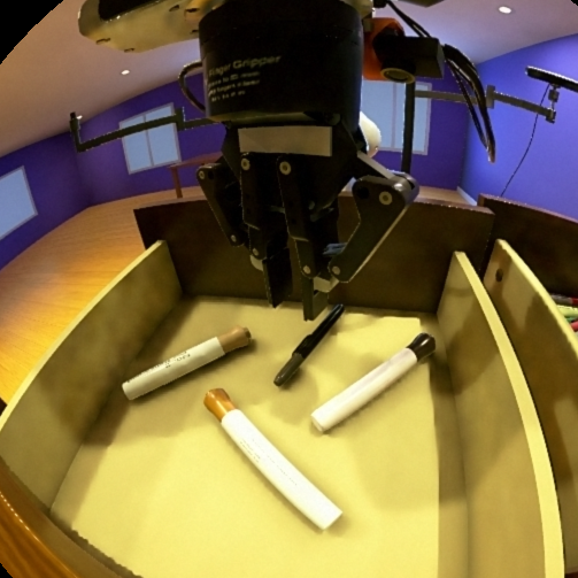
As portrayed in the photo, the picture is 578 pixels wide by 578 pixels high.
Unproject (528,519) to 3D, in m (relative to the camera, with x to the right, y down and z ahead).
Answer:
(0.092, 0.089, 0.050)

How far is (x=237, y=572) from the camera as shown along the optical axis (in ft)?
0.30

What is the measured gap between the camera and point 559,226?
0.19 meters

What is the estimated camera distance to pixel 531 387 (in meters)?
0.14

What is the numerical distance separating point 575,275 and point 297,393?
34.4cm

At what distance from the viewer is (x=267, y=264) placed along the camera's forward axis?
174 mm

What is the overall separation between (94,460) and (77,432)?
0.03 meters

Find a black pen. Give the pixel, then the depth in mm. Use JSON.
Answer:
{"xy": [321, 331], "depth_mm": 230}

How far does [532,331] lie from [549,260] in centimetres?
13.7

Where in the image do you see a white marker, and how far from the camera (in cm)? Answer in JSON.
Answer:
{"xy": [243, 432], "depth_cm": 15.1}

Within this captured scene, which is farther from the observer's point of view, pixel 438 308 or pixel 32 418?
pixel 438 308

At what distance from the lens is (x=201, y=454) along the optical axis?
15.6 cm

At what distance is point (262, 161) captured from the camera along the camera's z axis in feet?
0.43

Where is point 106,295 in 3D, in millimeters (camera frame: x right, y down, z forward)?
(-155, 2, 201)

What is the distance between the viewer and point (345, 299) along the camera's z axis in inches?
10.47

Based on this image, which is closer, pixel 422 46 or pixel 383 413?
pixel 422 46

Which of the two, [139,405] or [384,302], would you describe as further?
[384,302]

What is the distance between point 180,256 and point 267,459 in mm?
223

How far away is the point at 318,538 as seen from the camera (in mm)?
106
